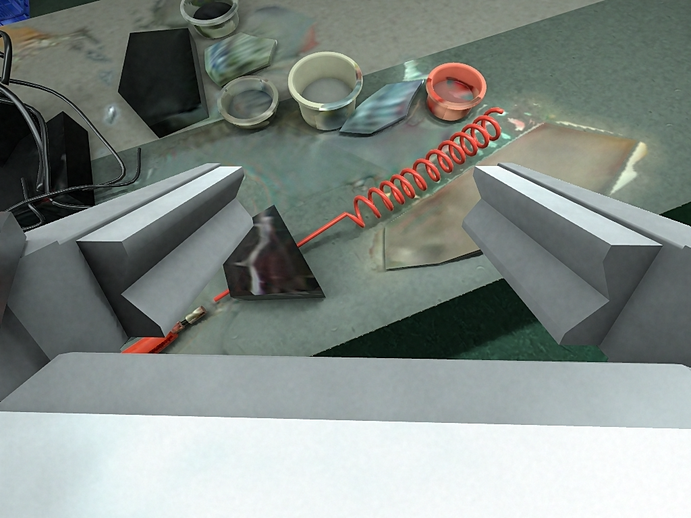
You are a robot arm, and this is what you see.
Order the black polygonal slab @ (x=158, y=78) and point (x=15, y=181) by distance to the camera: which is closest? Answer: Point (x=15, y=181), by the look of it.
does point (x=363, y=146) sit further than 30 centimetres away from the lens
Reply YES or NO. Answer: YES
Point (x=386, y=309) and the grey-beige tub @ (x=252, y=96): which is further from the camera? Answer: The grey-beige tub @ (x=252, y=96).
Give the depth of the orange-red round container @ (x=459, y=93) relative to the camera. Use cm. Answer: Roughly 68.7 centimetres.
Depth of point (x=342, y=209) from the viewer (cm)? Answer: 63.0 centimetres from the camera.
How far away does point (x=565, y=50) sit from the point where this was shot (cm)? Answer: 76.4 centimetres.
